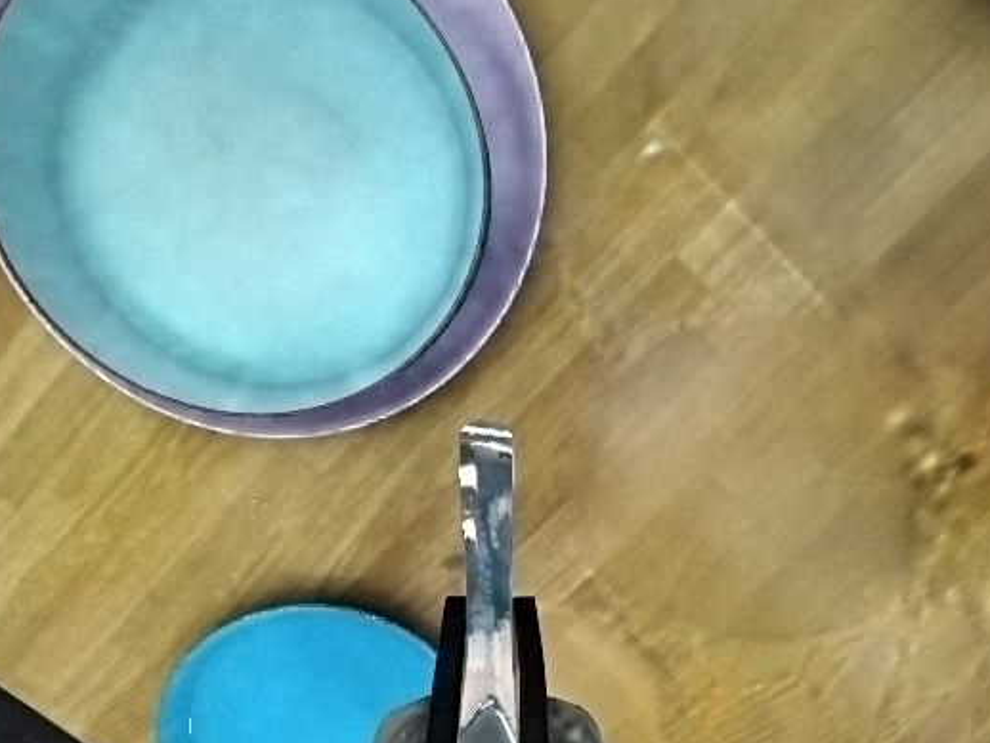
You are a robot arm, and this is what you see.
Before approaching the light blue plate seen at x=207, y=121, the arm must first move twelve centimetres to the left and seventeen centimetres up.
